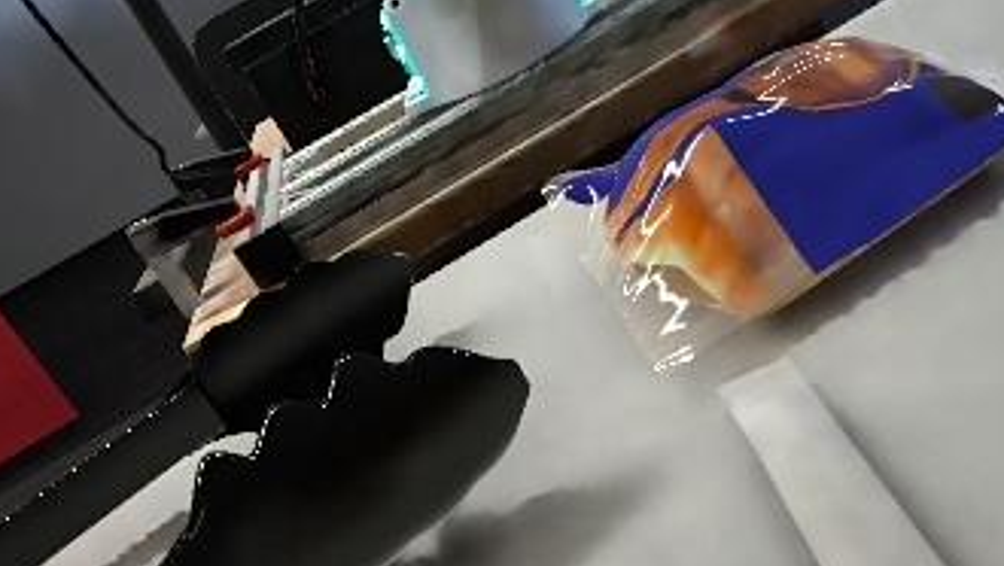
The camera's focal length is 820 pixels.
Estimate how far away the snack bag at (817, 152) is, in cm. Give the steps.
True size ≈ 10.4 cm
Opposite edges: (599, 283), (957, 70)
Size in pixels = √((957 − 599)² + (283 − 70)²) = 417 px
Distance from the camera = focal length × true size ÷ size in pixels = 820 × 10.4 ÷ 417 = 20.5 cm
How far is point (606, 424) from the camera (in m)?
0.179
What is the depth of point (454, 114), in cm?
60.3
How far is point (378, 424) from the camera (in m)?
0.154
